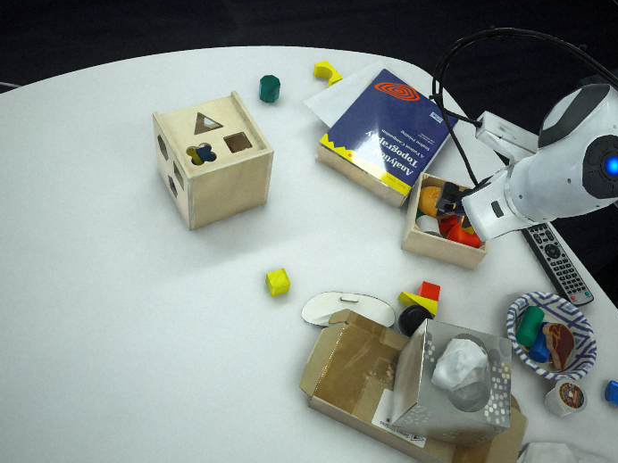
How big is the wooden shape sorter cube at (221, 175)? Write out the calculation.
Physical size ≈ 18.9 cm
Endpoints: (196, 104), (235, 214)
Size in the image = √((235 − 196)² + (214 − 104)²) = 117 px
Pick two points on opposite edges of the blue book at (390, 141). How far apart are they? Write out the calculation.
Physical size ≈ 18.7 cm
Endpoints: (345, 110), (427, 167)
Size in the image = √((427 − 345)² + (167 − 110)²) = 100 px
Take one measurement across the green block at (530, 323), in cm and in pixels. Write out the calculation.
Physical size ≈ 6.7 cm
Endpoints: (522, 345), (537, 306)
Size in the image = √((537 − 522)² + (345 − 306)²) = 42 px
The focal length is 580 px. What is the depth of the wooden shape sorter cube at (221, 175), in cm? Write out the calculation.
Distance from the camera = focal length × physical size / size in the image = 580 × 18.9 / 117 = 93.7 cm
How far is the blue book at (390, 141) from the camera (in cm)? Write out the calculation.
Distance from the camera = focal length × physical size / size in the image = 580 × 18.7 / 100 = 108.5 cm
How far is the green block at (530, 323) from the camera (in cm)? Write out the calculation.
Distance from the camera = focal length × physical size / size in the image = 580 × 6.7 / 42 = 92.5 cm
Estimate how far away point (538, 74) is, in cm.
259.1
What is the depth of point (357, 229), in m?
1.00
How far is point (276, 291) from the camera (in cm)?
88.4
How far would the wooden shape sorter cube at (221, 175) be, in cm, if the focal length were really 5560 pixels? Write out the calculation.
Distance from the camera = focal length × physical size / size in the image = 5560 × 18.9 / 117 = 898.2 cm
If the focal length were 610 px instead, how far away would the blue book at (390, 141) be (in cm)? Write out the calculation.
Distance from the camera = focal length × physical size / size in the image = 610 × 18.7 / 100 = 114.1 cm
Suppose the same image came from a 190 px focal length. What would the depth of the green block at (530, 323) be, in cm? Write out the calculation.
Distance from the camera = focal length × physical size / size in the image = 190 × 6.7 / 42 = 30.3 cm
